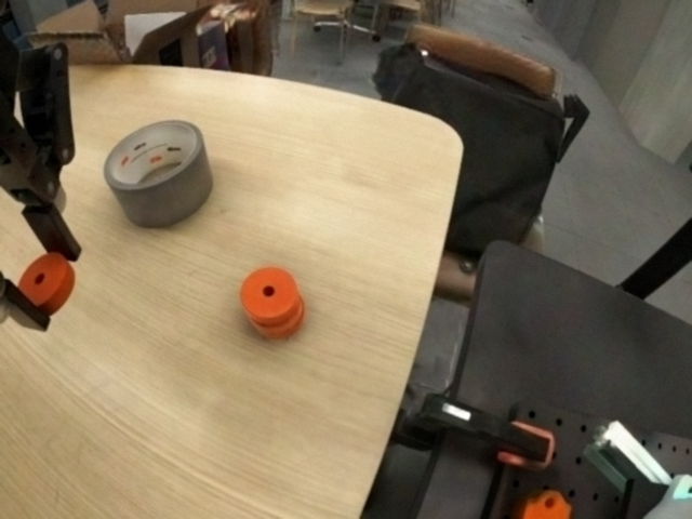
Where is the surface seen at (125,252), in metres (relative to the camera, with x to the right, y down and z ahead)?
(-0.186, -0.006, 0.250)

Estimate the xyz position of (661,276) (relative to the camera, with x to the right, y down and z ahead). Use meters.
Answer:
(0.331, 0.018, 0.254)

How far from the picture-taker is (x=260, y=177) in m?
0.306

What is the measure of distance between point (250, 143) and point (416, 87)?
38.5 centimetres

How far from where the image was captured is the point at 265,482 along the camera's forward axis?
0.561 feet

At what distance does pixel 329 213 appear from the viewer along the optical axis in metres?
0.287

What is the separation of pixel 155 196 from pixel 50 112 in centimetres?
13.4

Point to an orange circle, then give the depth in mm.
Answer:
[281,327], 208 mm

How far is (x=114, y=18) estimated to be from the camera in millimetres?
595

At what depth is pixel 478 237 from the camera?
0.575 m

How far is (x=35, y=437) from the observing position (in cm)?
15.5

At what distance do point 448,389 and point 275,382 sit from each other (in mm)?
858

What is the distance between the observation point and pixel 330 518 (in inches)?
6.37

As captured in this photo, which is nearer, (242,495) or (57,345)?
(242,495)

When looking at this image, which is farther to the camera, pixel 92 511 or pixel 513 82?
pixel 513 82

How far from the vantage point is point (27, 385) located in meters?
0.175

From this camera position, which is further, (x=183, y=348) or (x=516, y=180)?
(x=516, y=180)

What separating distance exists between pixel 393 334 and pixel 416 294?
3.8 centimetres
